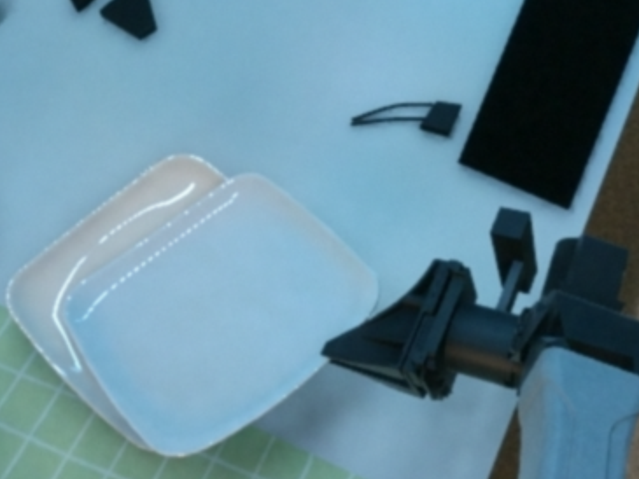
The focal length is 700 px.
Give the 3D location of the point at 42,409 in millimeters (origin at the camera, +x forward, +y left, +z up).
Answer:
(668, 251, -158)

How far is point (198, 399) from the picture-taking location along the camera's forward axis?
59.2 centimetres

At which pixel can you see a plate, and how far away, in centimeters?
(140, 322), 66.0 centimeters

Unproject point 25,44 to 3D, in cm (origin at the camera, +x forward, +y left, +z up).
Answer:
(85.3, 32.2, 21.3)

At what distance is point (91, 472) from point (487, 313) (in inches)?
15.09

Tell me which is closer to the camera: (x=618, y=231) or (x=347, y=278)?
(x=347, y=278)

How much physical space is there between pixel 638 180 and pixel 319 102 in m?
1.119

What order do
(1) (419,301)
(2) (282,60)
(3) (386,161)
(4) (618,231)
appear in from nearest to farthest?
(1) (419,301), (3) (386,161), (2) (282,60), (4) (618,231)

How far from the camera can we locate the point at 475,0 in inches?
34.88

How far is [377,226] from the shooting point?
2.458 ft

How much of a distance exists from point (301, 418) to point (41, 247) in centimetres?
31.4

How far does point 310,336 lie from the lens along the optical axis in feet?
1.977

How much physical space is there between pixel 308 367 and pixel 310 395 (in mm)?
102

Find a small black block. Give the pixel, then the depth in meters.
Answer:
(128, 4), 0.865 meters

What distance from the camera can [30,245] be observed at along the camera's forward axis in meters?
0.743

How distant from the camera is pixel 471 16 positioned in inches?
34.45

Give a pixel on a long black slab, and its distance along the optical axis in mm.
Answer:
(596, 4), 866 mm

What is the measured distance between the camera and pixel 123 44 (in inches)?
33.60

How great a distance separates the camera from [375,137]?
798 mm

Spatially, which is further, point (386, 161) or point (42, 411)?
point (386, 161)
